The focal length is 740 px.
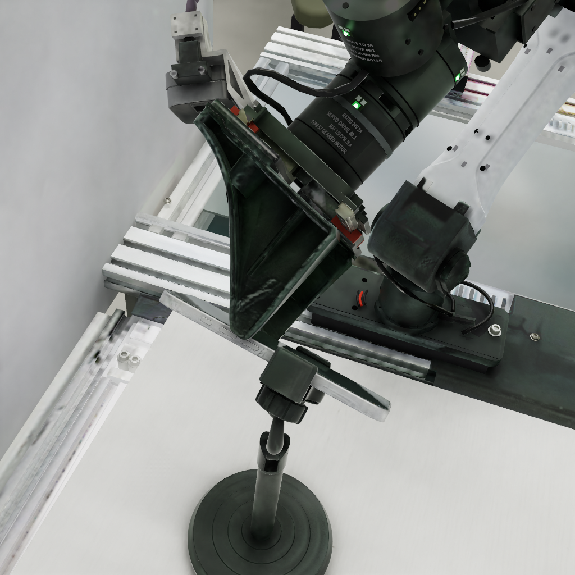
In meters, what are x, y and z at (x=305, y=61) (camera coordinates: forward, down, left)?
(1.079, -0.328, -0.026)

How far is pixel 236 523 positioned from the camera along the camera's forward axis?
1.912 feet

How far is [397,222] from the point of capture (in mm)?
633

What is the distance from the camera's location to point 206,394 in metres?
0.679

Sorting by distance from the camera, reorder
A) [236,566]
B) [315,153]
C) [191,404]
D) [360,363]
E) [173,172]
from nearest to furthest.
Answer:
1. [315,153]
2. [236,566]
3. [191,404]
4. [360,363]
5. [173,172]

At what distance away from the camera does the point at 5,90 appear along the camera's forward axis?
0.518m

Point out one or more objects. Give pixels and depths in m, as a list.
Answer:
- black phone stand (282, 519): 0.588 m

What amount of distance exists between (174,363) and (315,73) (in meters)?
0.544

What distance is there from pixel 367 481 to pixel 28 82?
1.368 ft

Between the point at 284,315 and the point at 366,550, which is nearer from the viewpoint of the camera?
the point at 284,315

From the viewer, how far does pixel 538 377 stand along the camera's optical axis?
72.9 cm

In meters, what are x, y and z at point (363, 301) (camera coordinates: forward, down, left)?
(0.740, 0.014, -0.075)

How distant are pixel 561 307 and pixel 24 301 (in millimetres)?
538

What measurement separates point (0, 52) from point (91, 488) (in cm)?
34.2

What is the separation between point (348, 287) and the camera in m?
0.751

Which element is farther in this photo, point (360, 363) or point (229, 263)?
point (229, 263)

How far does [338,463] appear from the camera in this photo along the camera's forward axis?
0.644 meters

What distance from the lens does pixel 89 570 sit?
565mm
